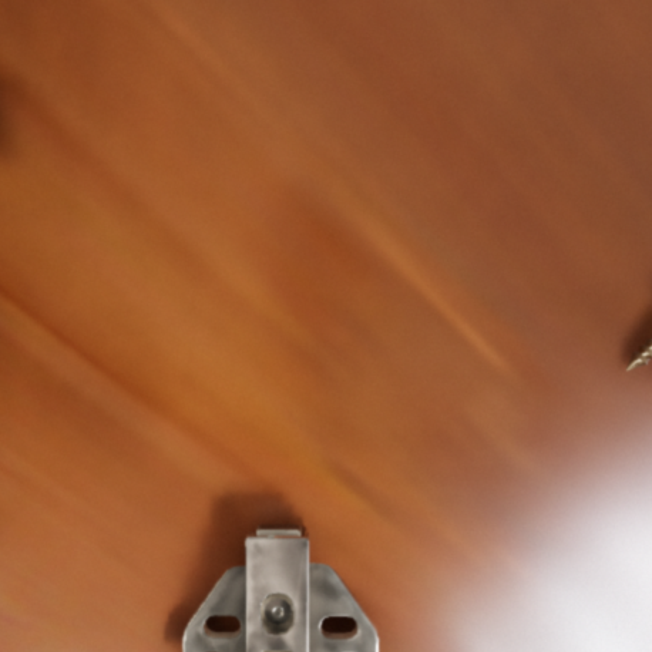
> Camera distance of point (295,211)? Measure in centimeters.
11.2 centimeters
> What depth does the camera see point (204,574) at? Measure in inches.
5.2 inches
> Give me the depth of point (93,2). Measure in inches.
4.0 inches
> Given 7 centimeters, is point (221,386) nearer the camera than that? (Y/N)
N
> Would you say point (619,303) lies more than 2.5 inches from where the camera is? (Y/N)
Y
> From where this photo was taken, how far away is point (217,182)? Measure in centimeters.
11.0 centimeters
